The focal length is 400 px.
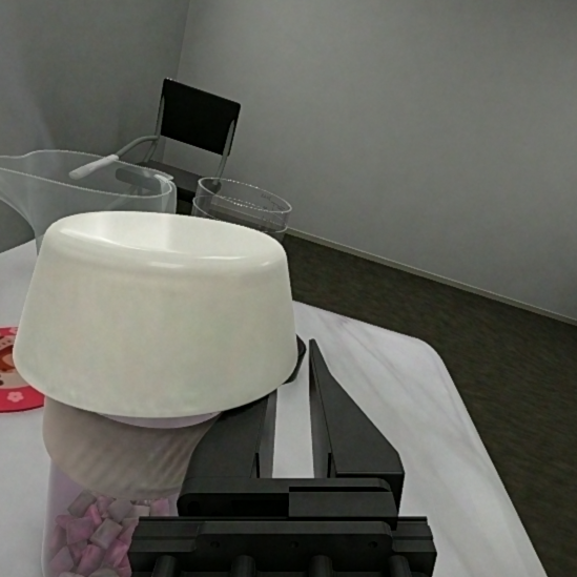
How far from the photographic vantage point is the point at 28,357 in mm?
133

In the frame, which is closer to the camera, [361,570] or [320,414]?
[361,570]

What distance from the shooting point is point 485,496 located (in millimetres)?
387

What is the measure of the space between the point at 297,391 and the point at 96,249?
0.351m

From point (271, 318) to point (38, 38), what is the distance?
74.54 inches

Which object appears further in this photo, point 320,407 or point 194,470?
point 320,407

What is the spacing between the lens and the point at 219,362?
0.131m

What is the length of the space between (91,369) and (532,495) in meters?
1.823

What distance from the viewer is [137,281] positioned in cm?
12.3

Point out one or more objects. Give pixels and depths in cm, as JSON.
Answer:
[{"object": "white bowl", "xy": [149, 300], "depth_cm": 12.3}]

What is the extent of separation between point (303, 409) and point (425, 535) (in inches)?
12.69

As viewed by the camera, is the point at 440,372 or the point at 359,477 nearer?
the point at 359,477

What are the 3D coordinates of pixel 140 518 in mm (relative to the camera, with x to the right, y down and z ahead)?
(-41, 64, 111)

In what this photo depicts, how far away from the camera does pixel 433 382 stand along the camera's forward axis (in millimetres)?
555

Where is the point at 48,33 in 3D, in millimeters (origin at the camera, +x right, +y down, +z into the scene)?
(-914, -972, 1560)

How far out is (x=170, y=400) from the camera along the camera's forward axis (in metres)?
0.125

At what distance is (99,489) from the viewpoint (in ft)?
0.546

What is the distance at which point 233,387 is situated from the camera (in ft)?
0.441
